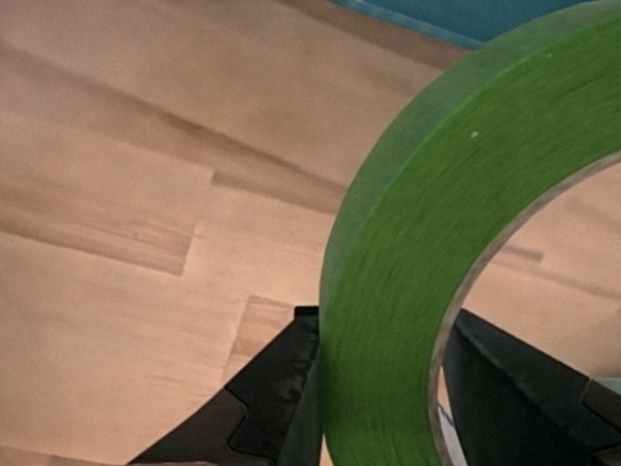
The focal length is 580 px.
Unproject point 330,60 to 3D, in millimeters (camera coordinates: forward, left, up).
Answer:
(227, -8, 67)

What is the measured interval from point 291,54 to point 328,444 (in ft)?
0.54

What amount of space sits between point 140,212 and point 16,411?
0.331 feet

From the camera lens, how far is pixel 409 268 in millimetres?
87

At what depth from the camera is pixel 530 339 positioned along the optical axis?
0.28 meters

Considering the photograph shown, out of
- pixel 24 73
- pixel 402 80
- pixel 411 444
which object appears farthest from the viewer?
pixel 402 80

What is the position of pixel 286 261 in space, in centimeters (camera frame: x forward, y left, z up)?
(24.7, 1.0, -1.2)

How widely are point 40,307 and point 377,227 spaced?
0.633 ft

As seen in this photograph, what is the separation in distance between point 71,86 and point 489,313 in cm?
20.3

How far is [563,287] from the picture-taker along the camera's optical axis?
0.28 m

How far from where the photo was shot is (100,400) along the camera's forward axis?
0.25 m

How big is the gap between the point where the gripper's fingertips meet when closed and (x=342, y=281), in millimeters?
26

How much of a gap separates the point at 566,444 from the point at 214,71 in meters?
0.19

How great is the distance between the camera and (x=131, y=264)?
236mm

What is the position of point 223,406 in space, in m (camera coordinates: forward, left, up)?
(0.070, 0.010, -0.021)

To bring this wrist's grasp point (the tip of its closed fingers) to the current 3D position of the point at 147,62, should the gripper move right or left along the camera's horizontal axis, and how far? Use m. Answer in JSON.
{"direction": "left", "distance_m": 0.073}

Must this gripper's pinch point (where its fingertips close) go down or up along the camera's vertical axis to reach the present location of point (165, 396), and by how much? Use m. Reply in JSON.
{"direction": "down", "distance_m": 0.051}

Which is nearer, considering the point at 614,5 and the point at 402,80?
the point at 614,5

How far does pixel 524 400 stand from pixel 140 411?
218 millimetres

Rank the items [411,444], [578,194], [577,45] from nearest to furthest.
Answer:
[577,45] < [411,444] < [578,194]

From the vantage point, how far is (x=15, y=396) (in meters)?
0.24

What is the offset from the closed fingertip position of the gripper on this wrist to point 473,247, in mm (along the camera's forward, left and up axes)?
(-24, -12, 18)

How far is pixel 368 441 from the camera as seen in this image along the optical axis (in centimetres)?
9.8

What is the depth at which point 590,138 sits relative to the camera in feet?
0.26

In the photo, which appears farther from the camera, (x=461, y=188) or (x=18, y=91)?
(x=18, y=91)

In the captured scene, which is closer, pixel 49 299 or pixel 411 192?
pixel 411 192

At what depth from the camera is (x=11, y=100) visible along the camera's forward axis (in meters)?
0.21
